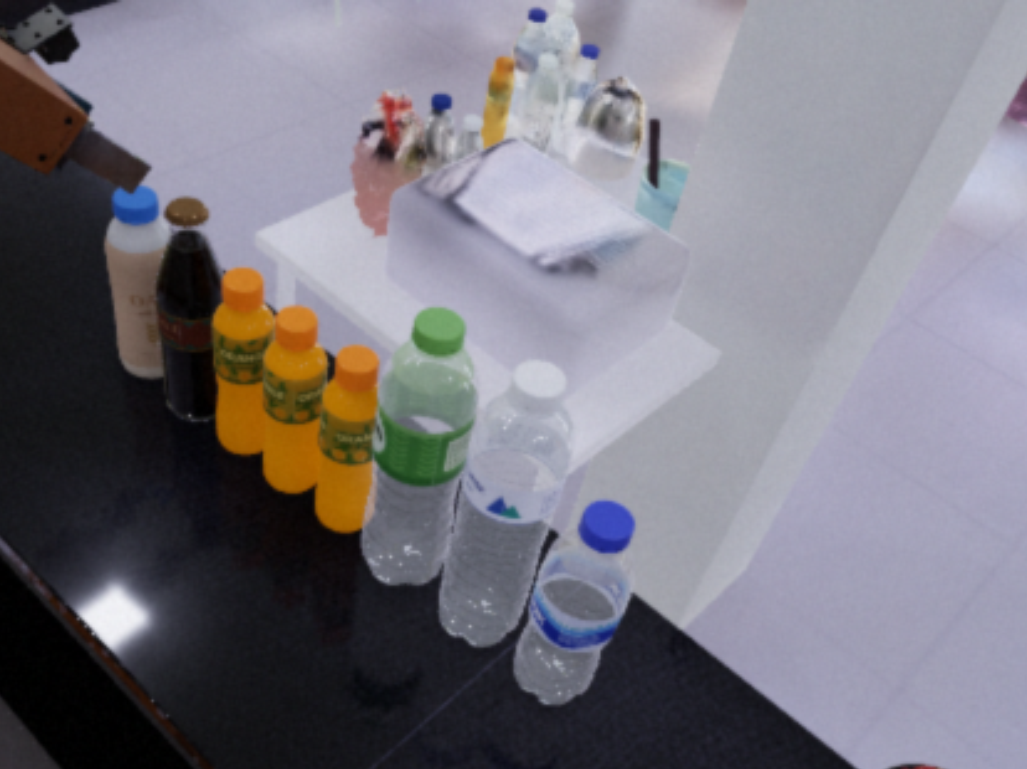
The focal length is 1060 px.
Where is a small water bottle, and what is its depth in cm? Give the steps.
Pixel: (591, 589)
Endpoints: (531, 604), (612, 634)
Size in pixels = sqrt((612 - 531)^2 + (634 - 604)^2) = 86 px
Real size: about 5.3 cm
Distance from the camera = focal length * real size / size in pixels = 1060 * 5.3 / 86 = 65.3 cm
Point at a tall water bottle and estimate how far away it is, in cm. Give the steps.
Pixel: (512, 542)
Endpoints: (456, 509), (547, 533)
Size in pixels = sqrt((547 - 456)^2 + (533 - 509)^2) = 94 px
Real size: about 5.8 cm
Distance from the camera = focal length * real size / size in pixels = 1060 * 5.8 / 94 = 65.4 cm
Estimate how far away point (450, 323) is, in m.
0.619
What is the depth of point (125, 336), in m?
0.849
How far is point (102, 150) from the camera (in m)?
0.679
